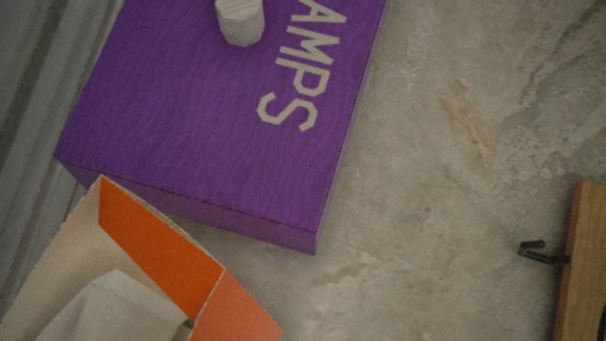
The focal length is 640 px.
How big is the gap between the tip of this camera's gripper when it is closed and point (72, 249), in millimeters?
147

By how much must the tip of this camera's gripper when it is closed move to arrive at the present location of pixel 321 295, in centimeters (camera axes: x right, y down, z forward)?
(1.0, 5.0, 23.4)

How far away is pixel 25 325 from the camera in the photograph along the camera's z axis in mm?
204

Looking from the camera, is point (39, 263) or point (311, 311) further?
point (311, 311)

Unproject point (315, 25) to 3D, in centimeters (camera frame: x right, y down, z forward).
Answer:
(0.6, -7.1, 31.4)

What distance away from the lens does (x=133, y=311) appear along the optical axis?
0.790ft

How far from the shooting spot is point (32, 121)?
39.2 cm

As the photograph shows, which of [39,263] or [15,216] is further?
[15,216]

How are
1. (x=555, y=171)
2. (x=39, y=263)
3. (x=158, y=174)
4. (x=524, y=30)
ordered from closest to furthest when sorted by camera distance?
(x=39, y=263), (x=158, y=174), (x=555, y=171), (x=524, y=30)

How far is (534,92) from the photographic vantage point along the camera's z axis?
0.35 metres

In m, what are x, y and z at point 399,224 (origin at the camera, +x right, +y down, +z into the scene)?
(0.049, 0.028, 0.327)

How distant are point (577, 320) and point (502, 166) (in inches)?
3.38

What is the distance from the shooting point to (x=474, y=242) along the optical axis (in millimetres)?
323

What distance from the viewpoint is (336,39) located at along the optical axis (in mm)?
311

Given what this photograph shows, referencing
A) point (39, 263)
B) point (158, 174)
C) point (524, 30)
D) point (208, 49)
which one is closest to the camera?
point (39, 263)

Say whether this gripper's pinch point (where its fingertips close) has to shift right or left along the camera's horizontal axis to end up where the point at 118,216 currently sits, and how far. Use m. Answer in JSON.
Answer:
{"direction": "left", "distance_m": 0.056}

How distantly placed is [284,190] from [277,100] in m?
0.04

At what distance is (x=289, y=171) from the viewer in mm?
286

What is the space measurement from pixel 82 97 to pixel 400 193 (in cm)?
16.4

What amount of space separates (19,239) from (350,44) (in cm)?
20.0

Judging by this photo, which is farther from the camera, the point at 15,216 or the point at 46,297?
the point at 15,216

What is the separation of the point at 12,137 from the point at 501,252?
0.975 ft

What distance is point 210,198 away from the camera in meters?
0.28

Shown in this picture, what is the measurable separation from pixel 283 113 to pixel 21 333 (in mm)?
146

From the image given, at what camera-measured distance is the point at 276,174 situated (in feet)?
0.94

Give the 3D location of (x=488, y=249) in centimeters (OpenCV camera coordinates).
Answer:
(9.3, 4.0, 32.2)

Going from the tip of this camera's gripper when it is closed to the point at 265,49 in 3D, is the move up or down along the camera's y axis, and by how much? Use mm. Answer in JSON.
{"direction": "up", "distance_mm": 70}
